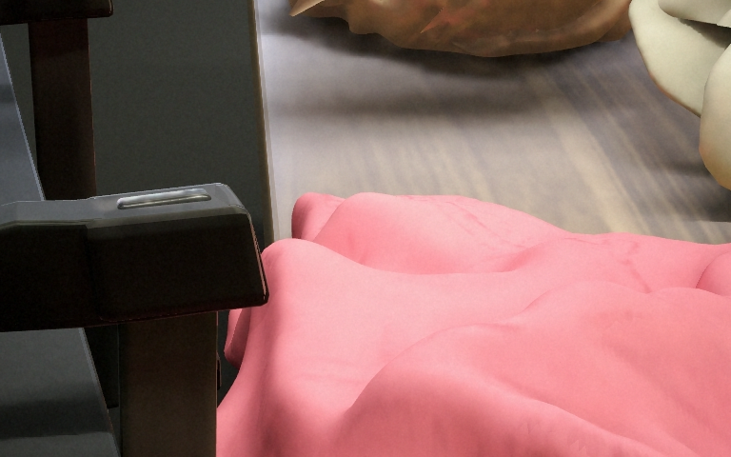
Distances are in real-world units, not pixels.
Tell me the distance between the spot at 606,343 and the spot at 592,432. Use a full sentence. The distance of the spot at 606,343 from the spot at 592,432 is about 3.2cm.
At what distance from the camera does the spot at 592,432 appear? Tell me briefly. The spot at 592,432 sits 34.1cm from the camera.
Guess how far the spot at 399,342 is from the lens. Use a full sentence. The estimated depth of the spot at 399,342 from the camera is 40.3cm.
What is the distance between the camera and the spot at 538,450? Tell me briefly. The camera is separated from the spot at 538,450 by 34.3cm.
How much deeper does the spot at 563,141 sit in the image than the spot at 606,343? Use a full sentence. Compared with the spot at 606,343, the spot at 563,141 is farther from the lens by 31.0cm.
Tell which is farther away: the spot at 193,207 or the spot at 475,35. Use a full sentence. Ranking the spot at 193,207 and the spot at 475,35 by depth, the farther comes out as the spot at 475,35.
